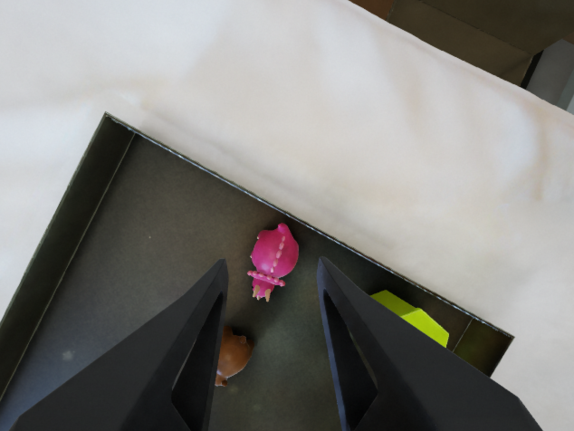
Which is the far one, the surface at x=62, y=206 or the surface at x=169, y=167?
the surface at x=169, y=167

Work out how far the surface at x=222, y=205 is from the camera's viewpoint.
about 0.177 m

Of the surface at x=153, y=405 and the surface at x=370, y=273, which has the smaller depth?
the surface at x=153, y=405

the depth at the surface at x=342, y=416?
about 0.080 m

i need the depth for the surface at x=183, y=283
about 0.175 m

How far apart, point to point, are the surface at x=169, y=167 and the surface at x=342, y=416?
about 0.179 m

